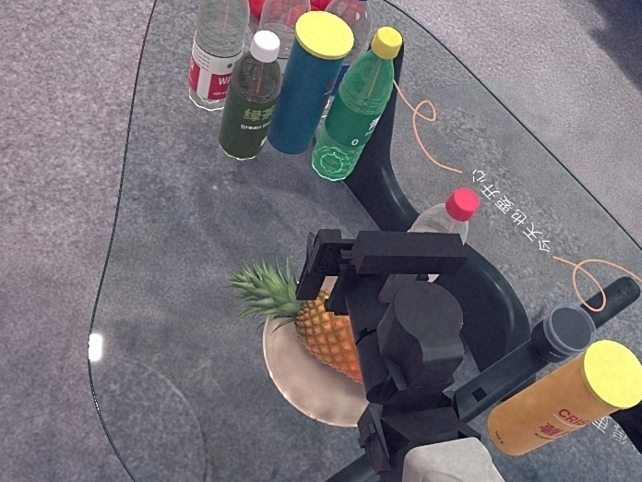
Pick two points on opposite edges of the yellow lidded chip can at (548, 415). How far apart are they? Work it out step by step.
Real span: about 6.4 cm
Opposite edges: (530, 385), (561, 435)
Span in the image = sqrt((561 - 530)^2 + (435 - 385)^2) = 59 px
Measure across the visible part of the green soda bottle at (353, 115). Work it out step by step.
Real span: about 6.2 cm
Opposite edges: (331, 105), (375, 126)
Span in the image = sqrt((375 - 331)^2 + (126 - 105)^2) = 49 px
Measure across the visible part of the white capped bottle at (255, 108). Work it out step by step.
Real span: about 6.2 cm
Opposite edges: (225, 100), (273, 113)
Span in the image = sqrt((273 - 225)^2 + (113 - 100)^2) = 50 px
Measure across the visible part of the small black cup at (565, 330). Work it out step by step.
Real span: about 8.5 cm
Opposite edges: (539, 355), (587, 312)
Span in the image = sqrt((587 - 539)^2 + (355 - 312)^2) = 64 px
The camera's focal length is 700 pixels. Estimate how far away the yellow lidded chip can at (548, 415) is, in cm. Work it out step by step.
Distance = focal length * real span / span in the image = 700 * 6.4 / 59 = 75.9 cm
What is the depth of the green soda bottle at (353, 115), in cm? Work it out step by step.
Distance = focal length * real span / span in the image = 700 * 6.2 / 49 = 88.6 cm
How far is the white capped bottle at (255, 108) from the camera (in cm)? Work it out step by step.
Distance = focal length * real span / span in the image = 700 * 6.2 / 50 = 86.8 cm
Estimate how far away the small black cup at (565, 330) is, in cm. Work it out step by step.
Distance = focal length * real span / span in the image = 700 * 8.5 / 64 = 93.0 cm
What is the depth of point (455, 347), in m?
0.524
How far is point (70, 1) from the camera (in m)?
1.463
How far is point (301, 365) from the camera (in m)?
0.828
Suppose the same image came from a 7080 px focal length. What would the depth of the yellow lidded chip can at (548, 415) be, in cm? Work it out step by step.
Distance = focal length * real span / span in the image = 7080 * 6.4 / 59 = 768.0 cm
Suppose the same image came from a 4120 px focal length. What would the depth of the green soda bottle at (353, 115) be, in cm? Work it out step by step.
Distance = focal length * real span / span in the image = 4120 * 6.2 / 49 = 521.3 cm
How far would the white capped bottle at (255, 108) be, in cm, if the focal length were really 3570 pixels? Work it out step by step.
Distance = focal length * real span / span in the image = 3570 * 6.2 / 50 = 442.7 cm
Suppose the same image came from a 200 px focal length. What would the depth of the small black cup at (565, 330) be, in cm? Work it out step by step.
Distance = focal length * real span / span in the image = 200 * 8.5 / 64 = 26.6 cm
